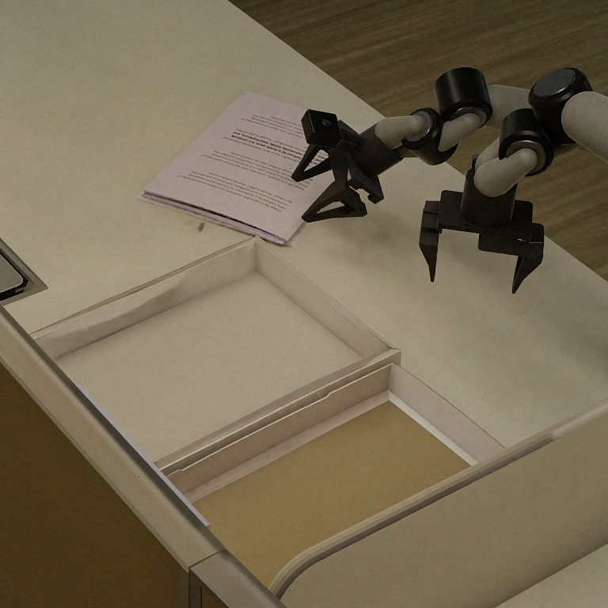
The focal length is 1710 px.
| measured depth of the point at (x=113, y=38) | 8.6 ft |
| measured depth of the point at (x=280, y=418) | 6.3 ft |
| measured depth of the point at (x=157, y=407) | 6.4 ft |
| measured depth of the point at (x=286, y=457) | 6.3 ft |
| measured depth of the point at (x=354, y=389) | 6.4 ft |
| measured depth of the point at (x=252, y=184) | 7.5 ft |
